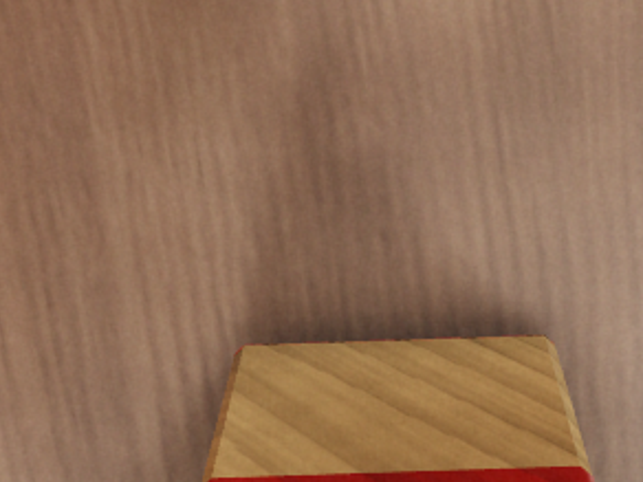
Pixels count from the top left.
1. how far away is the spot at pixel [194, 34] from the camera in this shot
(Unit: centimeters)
12.2
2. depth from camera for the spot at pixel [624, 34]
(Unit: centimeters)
12.0
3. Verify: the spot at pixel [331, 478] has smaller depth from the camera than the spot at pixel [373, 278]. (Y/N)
Y
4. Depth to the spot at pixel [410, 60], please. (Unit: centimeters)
12.2
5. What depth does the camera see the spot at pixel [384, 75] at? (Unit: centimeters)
12.2
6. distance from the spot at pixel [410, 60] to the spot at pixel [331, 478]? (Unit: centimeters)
4.0
